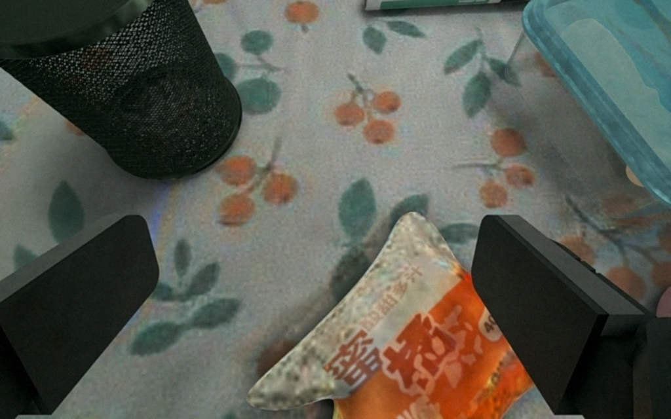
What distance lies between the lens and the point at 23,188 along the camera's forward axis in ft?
0.619

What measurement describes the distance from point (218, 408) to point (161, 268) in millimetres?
78

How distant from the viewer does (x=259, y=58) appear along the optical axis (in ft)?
0.729

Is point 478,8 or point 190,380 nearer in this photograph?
point 190,380

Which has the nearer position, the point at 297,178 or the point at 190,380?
the point at 190,380

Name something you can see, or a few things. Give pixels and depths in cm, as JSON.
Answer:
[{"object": "clear plastic box", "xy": [559, 105], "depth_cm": 18.0}, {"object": "black pen holder", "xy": [21, 22], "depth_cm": 10.3}]

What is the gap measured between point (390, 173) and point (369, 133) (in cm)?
3.1

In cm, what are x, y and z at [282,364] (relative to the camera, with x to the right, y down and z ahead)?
(-2.5, 7.2, 14.5)

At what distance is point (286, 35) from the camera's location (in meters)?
0.230

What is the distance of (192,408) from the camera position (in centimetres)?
15.2

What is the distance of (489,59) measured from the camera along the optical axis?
224mm

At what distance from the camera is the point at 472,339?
0.461ft

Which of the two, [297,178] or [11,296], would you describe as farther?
[297,178]

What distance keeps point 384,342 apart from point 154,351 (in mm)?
116

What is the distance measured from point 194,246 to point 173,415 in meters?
0.083

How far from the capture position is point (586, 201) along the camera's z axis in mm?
189

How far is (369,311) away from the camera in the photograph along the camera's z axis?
146 millimetres

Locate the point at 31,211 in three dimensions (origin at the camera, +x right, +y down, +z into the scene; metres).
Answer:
(-0.178, 0.001, 0.184)
